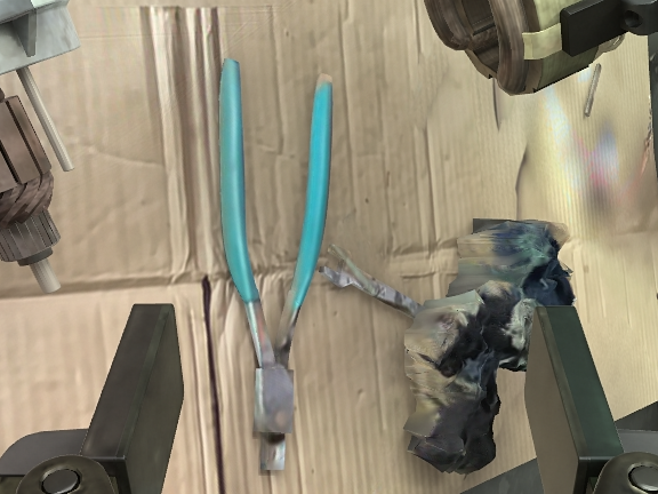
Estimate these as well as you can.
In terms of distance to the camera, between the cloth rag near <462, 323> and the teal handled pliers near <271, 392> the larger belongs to the cloth rag.
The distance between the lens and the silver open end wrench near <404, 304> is 67.5 cm.
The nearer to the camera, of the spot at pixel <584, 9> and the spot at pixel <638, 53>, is the spot at pixel <584, 9>.
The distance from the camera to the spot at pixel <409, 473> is 67.5 cm.
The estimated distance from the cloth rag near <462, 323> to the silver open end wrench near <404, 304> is 4.2 cm.
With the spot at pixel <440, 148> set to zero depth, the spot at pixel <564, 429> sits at -59.4 cm.
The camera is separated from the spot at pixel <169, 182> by 52.6 cm.
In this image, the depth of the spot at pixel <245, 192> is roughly 55.9 cm.
